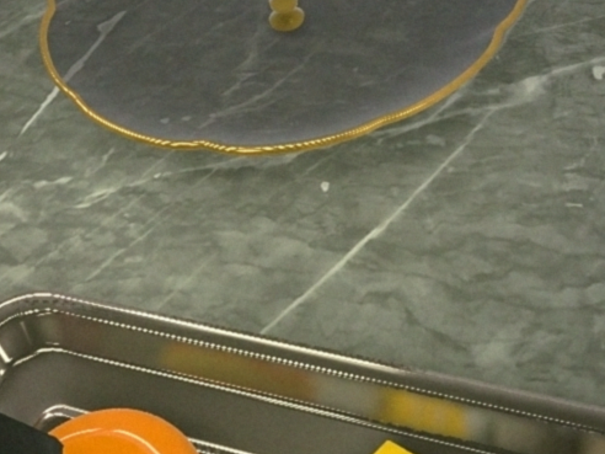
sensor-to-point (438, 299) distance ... 27.5 cm.
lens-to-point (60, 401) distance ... 27.0 cm.
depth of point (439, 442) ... 24.1 cm.
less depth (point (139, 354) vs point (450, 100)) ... Point (139, 354).
